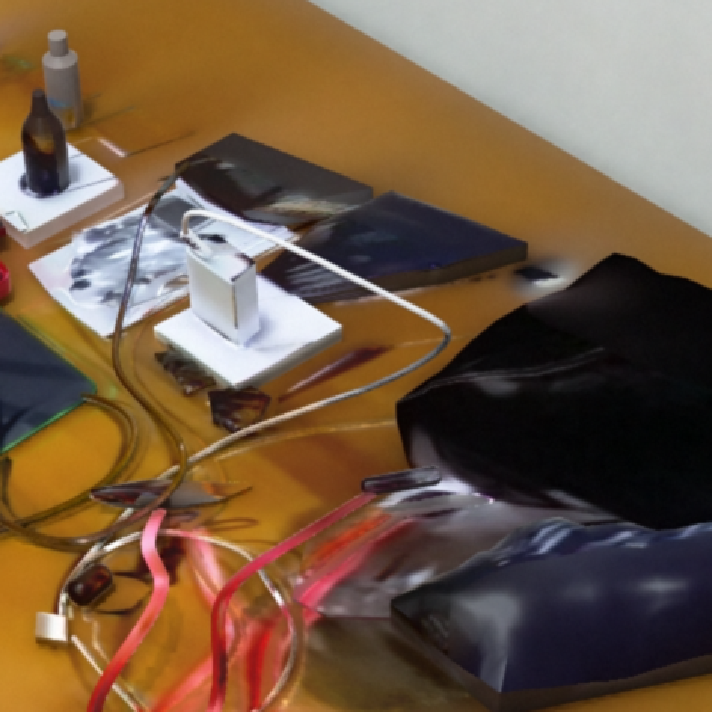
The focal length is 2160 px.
The dark reddish-brown cylinder @ (85, 589) lies at roughly 1.45 m from the camera.
The dark puffy bag @ (623, 586) has a depth from the camera of 1.40 m.
Measured from the camera, the closer of the point at (708, 463) and the point at (180, 198) is the point at (708, 463).
Relative to the camera, the point at (670, 466) sits at a depth of 1.49 m.
Between the point at (112, 290) and the point at (486, 676), the one that lies farther from the camera is the point at (112, 290).
